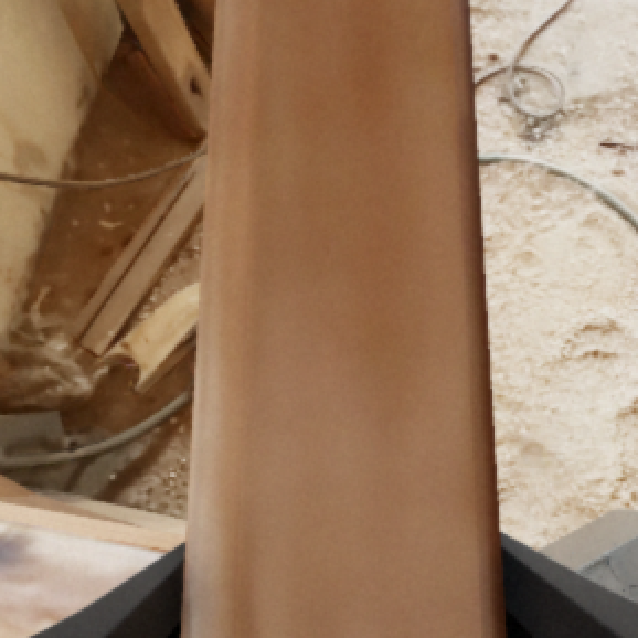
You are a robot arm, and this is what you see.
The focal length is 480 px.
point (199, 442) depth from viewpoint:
8.0cm
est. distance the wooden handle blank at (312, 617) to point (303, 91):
8.7cm
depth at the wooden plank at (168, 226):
124.0cm
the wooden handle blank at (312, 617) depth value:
6.3cm
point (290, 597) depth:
6.4cm
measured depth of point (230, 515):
7.0cm
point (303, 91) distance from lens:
9.3cm
